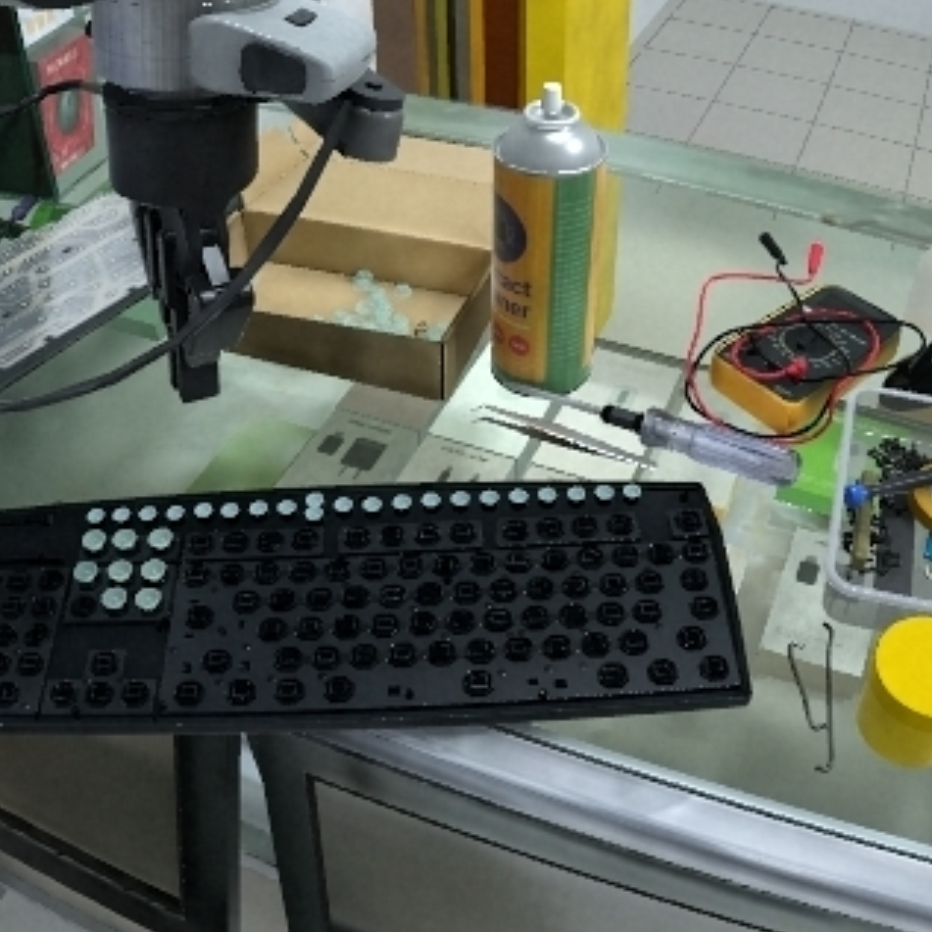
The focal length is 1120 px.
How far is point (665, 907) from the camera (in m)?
0.508
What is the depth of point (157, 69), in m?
0.451
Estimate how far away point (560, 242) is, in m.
0.611
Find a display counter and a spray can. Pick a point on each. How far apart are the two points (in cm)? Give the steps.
Display counter: pixel (374, 901), depth ~ 60.6 cm
Spray can: pixel (551, 257), depth ~ 61.7 cm
Difference in the image plane ~ 37.8 cm
Depth difference = 61.7 - 60.6 = 1.1 cm
Total distance = sqrt(difference in the image plane**2 + depth difference**2) = sqrt(37.8**2 + 1.1**2) = 37.8 cm
